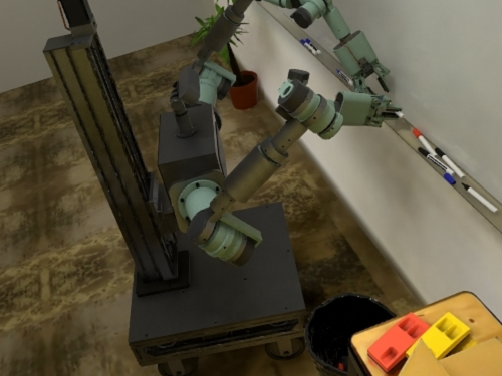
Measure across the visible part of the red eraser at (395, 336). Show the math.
Real span: about 5.8 cm
Edge pixels: (388, 329), (408, 349)
Span in the image = sqrt((408 - 388)^2 + (349 - 329)^2) = 28 px
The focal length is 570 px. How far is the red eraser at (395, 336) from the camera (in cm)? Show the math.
Depth = focal length * real span / span in the image = 570 * 5.8 / 28 = 118.1 cm
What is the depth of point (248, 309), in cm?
182.5
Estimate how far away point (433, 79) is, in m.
1.485
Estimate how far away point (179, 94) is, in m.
1.539
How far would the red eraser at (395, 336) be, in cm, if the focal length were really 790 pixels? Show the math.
Depth = focal length * real span / span in the image = 790 * 5.8 / 28 = 163.6 cm
